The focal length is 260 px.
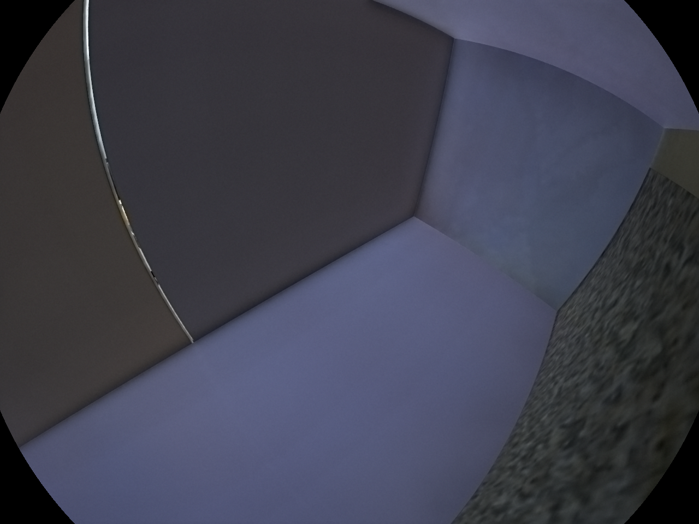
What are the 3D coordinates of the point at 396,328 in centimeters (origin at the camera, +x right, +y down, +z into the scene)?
(4.8, 6.8, 25.8)

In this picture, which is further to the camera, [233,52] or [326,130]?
[326,130]

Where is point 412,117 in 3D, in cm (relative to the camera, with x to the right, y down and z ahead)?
(7.4, -17.2, 27.3)

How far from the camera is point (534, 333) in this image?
26.1cm

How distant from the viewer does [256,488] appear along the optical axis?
13.4cm

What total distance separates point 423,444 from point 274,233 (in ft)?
0.738

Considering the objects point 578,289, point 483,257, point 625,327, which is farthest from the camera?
point 483,257

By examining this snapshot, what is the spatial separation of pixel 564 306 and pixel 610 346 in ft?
0.654

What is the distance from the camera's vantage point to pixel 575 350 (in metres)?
0.165

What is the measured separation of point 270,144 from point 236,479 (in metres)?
0.256

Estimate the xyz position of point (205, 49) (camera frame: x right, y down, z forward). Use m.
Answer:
(-0.084, -0.123, 0.099)

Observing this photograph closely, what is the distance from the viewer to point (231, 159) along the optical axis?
16.0 cm

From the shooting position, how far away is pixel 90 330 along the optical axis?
126 mm

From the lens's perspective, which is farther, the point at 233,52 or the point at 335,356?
the point at 335,356

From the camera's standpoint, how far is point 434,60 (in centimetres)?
23.6

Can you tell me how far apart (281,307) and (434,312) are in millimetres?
167

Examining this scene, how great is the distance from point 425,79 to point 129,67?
290 mm

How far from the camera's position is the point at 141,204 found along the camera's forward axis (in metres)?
0.126

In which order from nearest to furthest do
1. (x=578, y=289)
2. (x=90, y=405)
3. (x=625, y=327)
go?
(x=625, y=327), (x=90, y=405), (x=578, y=289)

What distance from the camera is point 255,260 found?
230mm

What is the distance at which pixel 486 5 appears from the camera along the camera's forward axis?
0.093m

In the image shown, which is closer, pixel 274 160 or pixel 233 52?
pixel 233 52

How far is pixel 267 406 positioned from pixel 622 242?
38.0 cm
